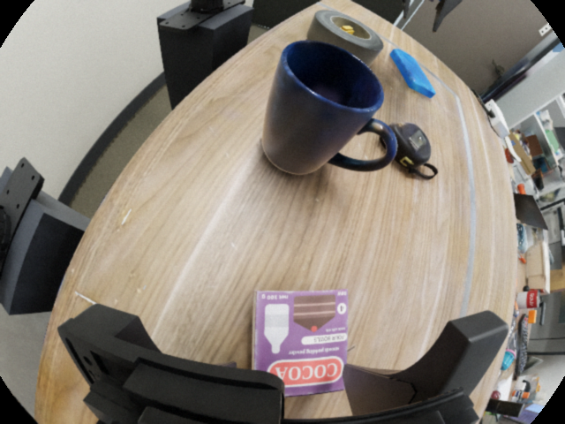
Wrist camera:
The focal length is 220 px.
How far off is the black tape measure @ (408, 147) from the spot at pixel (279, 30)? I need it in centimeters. Approximately 29.8 centimeters.
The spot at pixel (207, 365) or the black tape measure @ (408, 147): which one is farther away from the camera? The black tape measure @ (408, 147).
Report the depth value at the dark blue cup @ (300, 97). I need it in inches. Approximately 5.0 inches.
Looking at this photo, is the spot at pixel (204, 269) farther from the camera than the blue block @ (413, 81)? No.
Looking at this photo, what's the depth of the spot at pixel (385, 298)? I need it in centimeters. Approximately 21.1 centimeters.
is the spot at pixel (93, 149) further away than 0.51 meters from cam Yes.
